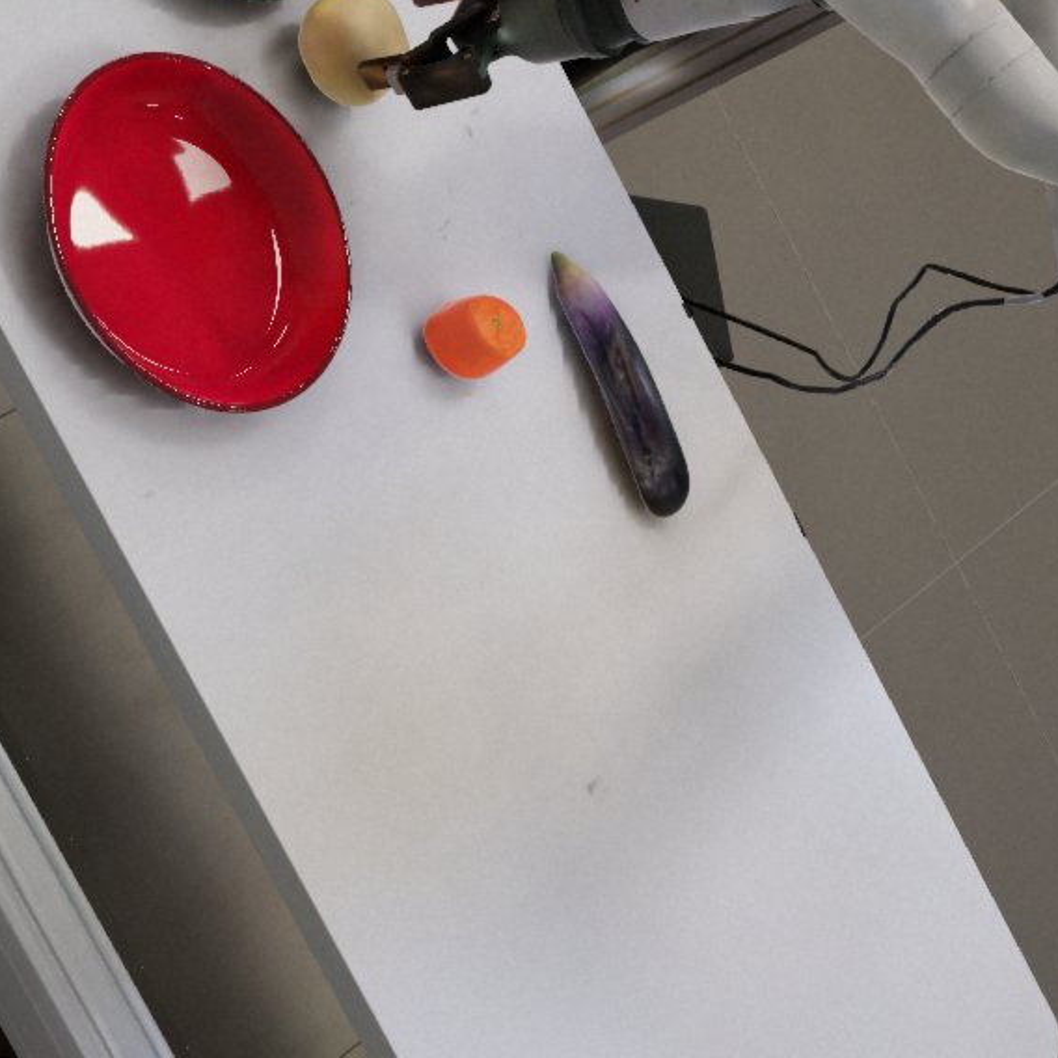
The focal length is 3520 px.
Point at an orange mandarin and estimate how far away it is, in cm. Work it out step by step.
Position in the image: (470, 334)
Edge pixels: (439, 363), (510, 304)
Apparent span = sqrt((510 - 439)^2 + (363 - 304)^2) = 92 px
Real span: about 6.5 cm
Depth = focal length * real span / apparent span = 3520 * 6.5 / 92 = 248.7 cm
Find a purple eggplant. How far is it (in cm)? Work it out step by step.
Position in the image: (664, 457)
Edge pixels: (575, 264), (677, 511)
Apparent span = sqrt((677 - 575)^2 + (511 - 264)^2) = 267 px
Real span: about 19.3 cm
Depth = focal length * real span / apparent span = 3520 * 19.3 / 267 = 254.4 cm
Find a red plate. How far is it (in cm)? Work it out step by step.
Position in the image: (222, 237)
Edge pixels: (110, 61), (281, 403)
Apparent span = sqrt((281 - 110)^2 + (403 - 61)^2) = 382 px
Real span: about 24.6 cm
Depth = focal length * real span / apparent span = 3520 * 24.6 / 382 = 226.7 cm
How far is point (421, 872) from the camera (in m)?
2.308
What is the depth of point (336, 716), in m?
2.294
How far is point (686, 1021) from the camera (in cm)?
244.0
